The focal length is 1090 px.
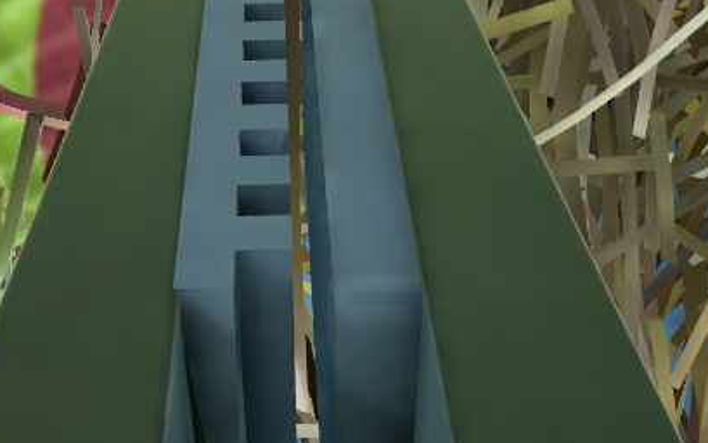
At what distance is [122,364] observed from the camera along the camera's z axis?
33 mm

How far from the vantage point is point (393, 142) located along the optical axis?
44mm

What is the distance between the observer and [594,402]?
0.105 ft

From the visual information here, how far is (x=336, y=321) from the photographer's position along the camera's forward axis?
37 mm

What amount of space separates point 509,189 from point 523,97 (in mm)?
151

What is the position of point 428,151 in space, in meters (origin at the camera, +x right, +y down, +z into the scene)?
(0.003, -0.003, 0.043)

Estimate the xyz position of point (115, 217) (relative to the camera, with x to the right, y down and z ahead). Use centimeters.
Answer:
(-0.9, 0.0, 3.9)

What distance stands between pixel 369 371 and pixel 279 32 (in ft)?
0.063

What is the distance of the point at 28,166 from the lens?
182 millimetres

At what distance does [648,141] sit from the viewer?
7.49 inches

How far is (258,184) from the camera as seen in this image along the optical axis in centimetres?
4.1

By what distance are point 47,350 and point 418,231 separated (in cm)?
1.3

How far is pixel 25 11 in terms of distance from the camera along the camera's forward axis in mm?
198

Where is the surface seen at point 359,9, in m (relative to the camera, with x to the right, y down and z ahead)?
(0.000, -0.011, 0.054)

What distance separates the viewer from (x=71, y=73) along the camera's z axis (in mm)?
206
